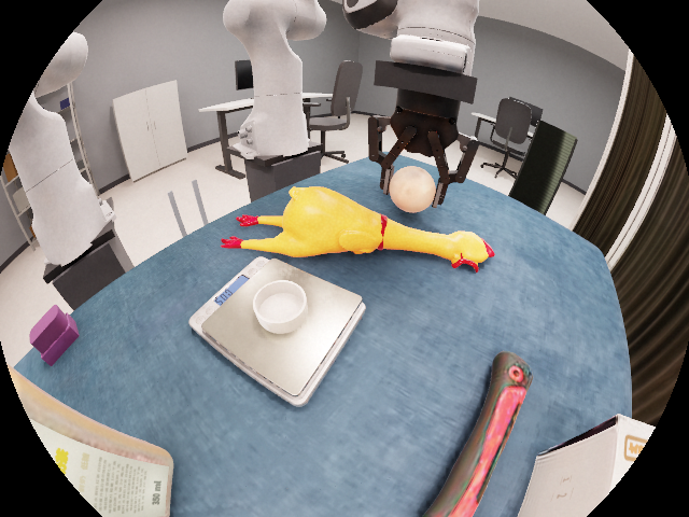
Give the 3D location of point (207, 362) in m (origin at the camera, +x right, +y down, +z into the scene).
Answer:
(-0.110, 0.083, 0.162)

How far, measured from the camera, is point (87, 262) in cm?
24.1

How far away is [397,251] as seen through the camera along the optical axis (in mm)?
277

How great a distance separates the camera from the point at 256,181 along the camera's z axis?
1.829ft

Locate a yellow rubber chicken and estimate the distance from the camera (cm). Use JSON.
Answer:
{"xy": [339, 217], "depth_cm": 24.0}

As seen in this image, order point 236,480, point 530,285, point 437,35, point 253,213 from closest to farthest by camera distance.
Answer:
1. point 236,480
2. point 437,35
3. point 530,285
4. point 253,213

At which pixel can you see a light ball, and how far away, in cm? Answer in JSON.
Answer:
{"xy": [416, 187], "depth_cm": 28.0}

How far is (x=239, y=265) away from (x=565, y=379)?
0.36 meters

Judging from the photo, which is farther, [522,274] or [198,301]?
[522,274]

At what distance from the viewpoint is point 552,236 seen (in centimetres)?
33.9

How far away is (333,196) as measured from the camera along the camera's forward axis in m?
0.24

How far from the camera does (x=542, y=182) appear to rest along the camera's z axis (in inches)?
33.72

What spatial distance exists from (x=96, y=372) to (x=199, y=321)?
0.13 metres

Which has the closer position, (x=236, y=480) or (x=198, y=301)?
(x=236, y=480)

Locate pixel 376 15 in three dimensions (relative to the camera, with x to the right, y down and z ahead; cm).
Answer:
(3.6, -27.2, 17.5)

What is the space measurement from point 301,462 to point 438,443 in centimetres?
9.2

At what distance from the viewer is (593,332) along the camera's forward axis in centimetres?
18.1

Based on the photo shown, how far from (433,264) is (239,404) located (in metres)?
0.23

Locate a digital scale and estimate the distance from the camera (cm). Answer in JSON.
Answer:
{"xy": [280, 363], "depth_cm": 15.2}

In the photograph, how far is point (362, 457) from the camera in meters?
0.12
